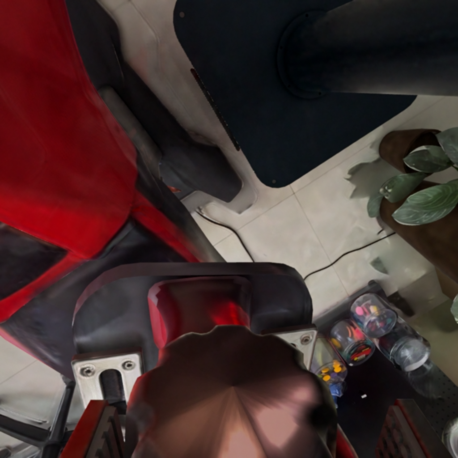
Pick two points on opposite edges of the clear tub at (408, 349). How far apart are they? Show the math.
Real size ≈ 19.7 cm
Opposite edges: (390, 330), (421, 364)
Apparent size = √((421 - 390)² + (364 - 330)²) = 46 px
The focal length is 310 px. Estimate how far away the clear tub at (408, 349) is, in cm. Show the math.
Distance from the camera = focal length × real size / apparent size = 310 × 19.7 / 46 = 132.8 cm
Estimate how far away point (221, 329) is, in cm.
9.8
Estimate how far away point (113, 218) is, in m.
0.25
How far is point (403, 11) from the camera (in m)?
0.37
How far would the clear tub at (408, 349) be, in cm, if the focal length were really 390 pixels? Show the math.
Distance from the camera = focal length × real size / apparent size = 390 × 19.7 / 46 = 167.0 cm
